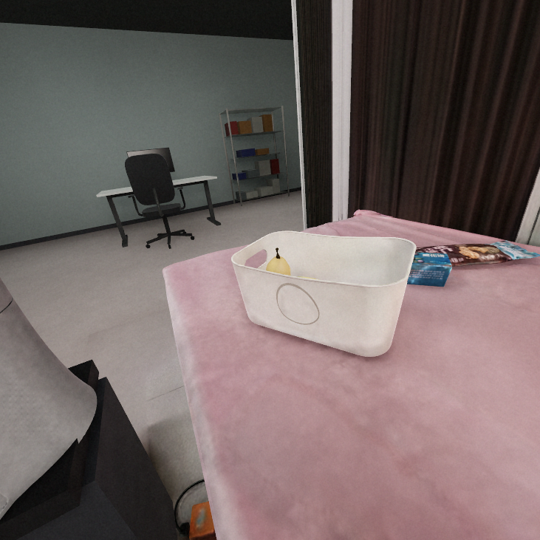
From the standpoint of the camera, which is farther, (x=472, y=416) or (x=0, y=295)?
(x=472, y=416)

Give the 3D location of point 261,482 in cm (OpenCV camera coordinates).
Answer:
(-0.7, 17.8, 21.0)

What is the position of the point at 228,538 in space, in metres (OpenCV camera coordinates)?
(-0.030, 0.195, 0.182)

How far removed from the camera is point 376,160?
103.6 cm

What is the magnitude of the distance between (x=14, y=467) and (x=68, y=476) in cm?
4.0

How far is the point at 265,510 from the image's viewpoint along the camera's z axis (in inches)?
7.58

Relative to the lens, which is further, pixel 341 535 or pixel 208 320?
pixel 208 320

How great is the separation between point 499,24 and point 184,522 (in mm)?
1464

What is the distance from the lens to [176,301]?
0.496m

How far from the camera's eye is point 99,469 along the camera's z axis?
0.241 m

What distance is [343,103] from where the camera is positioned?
115.2 centimetres

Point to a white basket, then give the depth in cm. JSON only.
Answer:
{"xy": [362, 295], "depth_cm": 27.2}

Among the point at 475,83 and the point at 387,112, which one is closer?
the point at 475,83

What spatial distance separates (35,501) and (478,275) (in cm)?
65.1

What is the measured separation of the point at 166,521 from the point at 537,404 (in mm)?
529

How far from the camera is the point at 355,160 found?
1188 mm

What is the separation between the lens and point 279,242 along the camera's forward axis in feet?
1.572

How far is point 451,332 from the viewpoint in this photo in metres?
0.346
